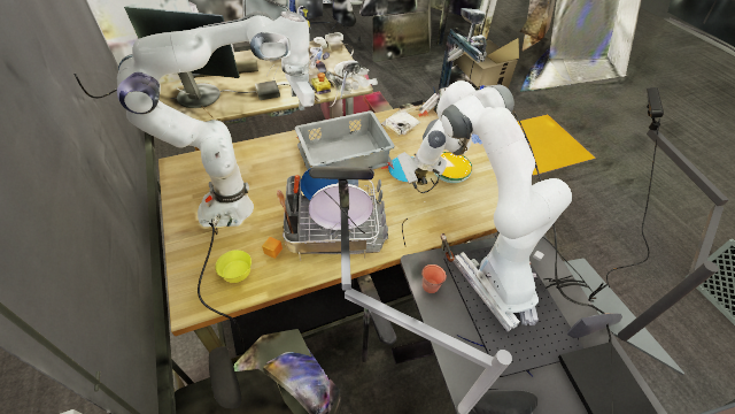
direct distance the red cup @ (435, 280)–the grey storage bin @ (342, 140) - 0.90 m
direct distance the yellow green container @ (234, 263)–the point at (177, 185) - 0.53 m
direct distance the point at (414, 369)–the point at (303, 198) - 1.02 m
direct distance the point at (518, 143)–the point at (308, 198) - 0.87 m
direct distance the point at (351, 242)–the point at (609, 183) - 2.33 m
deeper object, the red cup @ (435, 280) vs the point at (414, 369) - the point at (414, 369)
